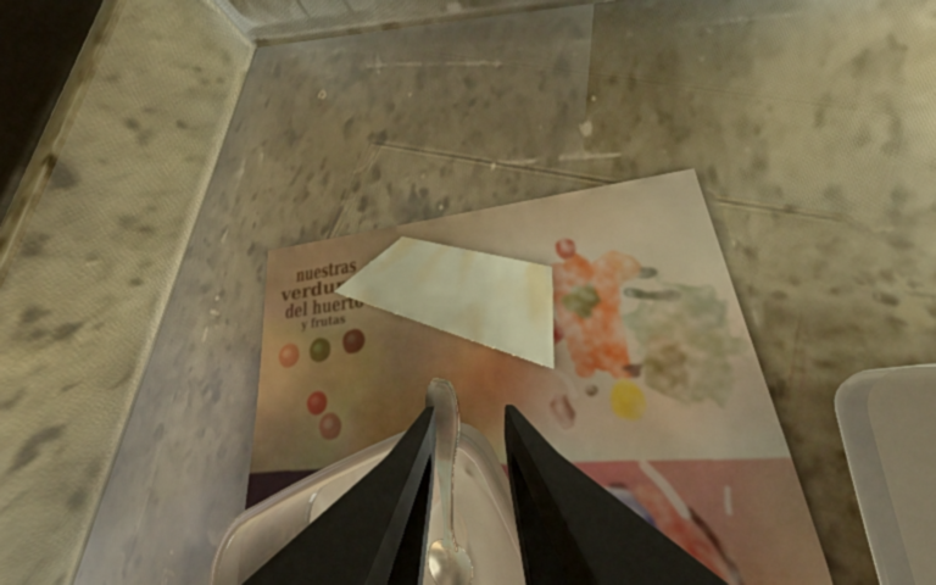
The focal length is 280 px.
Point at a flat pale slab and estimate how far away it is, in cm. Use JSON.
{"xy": [496, 297], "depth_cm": 16.9}
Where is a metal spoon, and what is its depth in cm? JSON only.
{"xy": [447, 563], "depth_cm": 14.1}
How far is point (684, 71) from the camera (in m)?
0.179
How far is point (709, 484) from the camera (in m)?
0.131
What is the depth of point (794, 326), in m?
0.139
